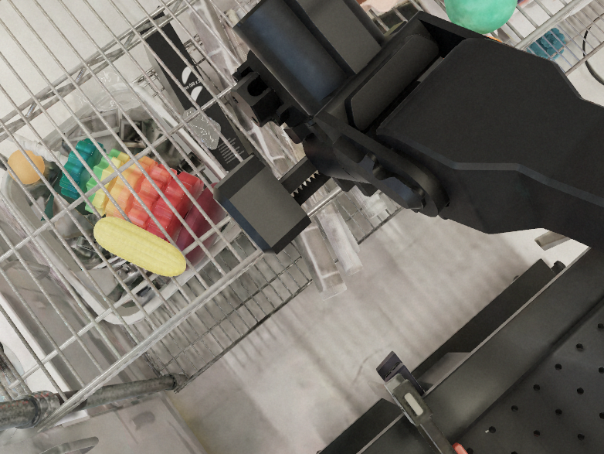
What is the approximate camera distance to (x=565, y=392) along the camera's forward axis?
51.9 cm

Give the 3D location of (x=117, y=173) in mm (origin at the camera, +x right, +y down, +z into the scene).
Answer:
(-179, -52, 610)

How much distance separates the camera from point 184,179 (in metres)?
1.00

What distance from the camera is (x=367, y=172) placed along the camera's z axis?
0.28 m

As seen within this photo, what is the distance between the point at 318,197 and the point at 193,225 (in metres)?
0.28

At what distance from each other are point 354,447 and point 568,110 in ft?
3.39

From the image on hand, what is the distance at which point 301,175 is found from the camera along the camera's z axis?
429 mm

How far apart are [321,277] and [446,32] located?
33.39 inches

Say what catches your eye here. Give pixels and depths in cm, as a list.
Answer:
- yellow corn toy [161,254]: 56.8 cm
- long transparent packaging [329,283]: 111.9 cm

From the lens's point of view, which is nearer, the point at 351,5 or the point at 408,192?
the point at 408,192

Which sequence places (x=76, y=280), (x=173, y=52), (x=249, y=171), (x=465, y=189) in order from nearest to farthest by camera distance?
(x=465, y=189) → (x=249, y=171) → (x=76, y=280) → (x=173, y=52)

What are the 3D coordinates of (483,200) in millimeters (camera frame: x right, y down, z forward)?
(72, -11, 251)

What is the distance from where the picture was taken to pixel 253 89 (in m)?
0.41

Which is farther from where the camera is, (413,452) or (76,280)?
(76,280)

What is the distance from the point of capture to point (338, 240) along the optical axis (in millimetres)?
1147

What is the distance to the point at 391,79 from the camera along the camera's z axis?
0.29 meters

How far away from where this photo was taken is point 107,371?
1.872ft

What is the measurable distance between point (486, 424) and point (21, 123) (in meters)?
0.53
